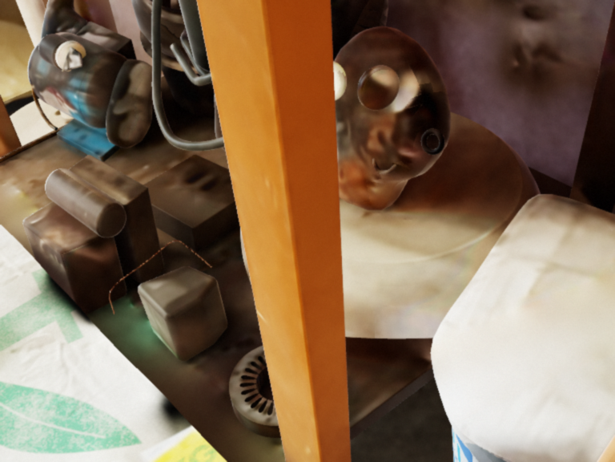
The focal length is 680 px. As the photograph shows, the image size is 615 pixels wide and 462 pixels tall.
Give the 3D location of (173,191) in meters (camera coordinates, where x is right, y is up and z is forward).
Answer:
(-0.173, 0.051, 0.880)

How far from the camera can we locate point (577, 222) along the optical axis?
1.935ft

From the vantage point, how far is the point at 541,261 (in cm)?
58.1

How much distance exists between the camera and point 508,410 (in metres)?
0.513

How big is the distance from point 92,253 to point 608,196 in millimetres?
555

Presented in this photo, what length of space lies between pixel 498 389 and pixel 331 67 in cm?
31.3

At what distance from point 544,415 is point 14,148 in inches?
34.30

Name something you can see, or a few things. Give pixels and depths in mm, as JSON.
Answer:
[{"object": "grey block", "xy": [166, 299], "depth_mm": 697}, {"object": "electric motor", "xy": [78, 72], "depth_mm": 955}]

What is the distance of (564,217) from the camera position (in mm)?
597

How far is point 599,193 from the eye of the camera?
0.727 m

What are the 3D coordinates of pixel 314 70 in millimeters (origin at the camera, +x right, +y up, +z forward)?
(3, 75, 320)

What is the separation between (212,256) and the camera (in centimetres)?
85.1

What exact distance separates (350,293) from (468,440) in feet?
0.579

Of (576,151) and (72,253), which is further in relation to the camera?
(576,151)

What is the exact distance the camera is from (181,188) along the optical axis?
2.896 feet

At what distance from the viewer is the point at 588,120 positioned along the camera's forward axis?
692 millimetres

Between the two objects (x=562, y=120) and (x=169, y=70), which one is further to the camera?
(x=169, y=70)

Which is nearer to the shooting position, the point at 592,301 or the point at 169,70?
the point at 592,301
